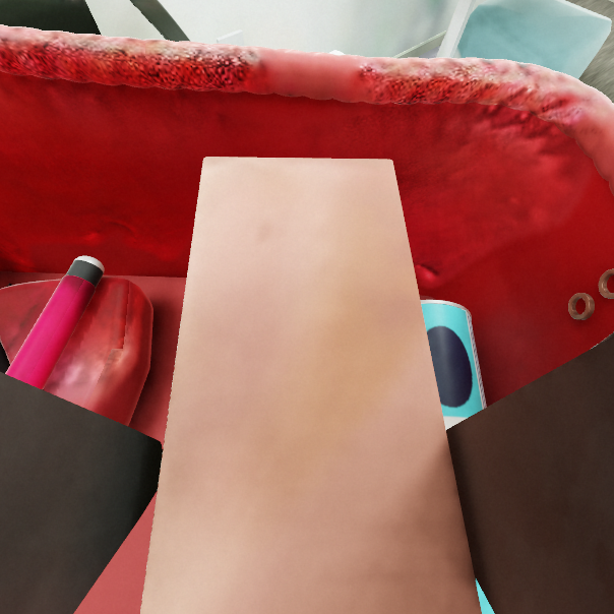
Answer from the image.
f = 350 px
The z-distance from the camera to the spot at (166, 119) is sixteen centimetres.
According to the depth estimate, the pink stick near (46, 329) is eighteen centimetres from the camera.
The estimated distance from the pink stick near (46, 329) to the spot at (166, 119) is twelve centimetres.
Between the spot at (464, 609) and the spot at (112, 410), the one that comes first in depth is the spot at (464, 609).
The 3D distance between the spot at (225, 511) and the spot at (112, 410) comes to fifteen centimetres.
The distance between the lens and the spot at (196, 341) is nine centimetres.
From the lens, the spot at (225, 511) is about seven centimetres away.
